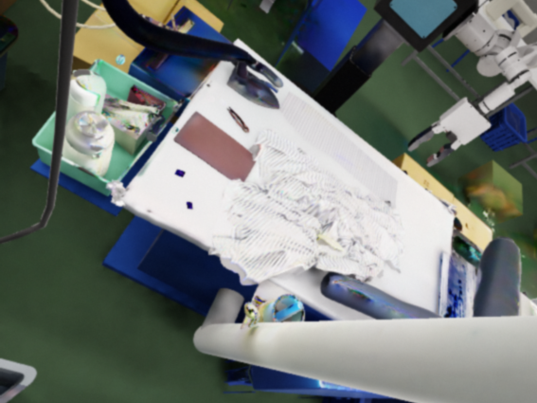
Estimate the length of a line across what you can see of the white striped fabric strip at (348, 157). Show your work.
Physical span: about 61.4 cm
Opposite edges: (284, 101), (395, 197)
Span in the image = sqrt((395 - 284)^2 + (197 - 101)^2) = 147 px
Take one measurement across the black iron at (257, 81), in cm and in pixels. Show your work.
Physical span: about 13.4 cm
Opposite edges: (246, 98), (267, 67)
Span in the image = sqrt((267 - 246)^2 + (98 - 67)^2) = 37 px
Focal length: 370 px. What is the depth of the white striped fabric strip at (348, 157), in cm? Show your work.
Depth = focal length * physical span / span in the image = 370 * 61.4 / 147 = 154.5 cm
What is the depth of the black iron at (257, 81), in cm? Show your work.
Depth = focal length * physical span / span in the image = 370 * 13.4 / 37 = 134.0 cm
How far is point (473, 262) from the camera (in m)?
1.896
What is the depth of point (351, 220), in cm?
129.3
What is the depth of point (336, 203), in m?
1.299
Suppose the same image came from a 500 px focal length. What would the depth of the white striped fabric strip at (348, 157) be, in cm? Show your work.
Depth = focal length * physical span / span in the image = 500 * 61.4 / 147 = 208.8 cm
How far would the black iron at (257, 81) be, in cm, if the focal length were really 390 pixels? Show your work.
Depth = focal length * physical span / span in the image = 390 * 13.4 / 37 = 141.2 cm
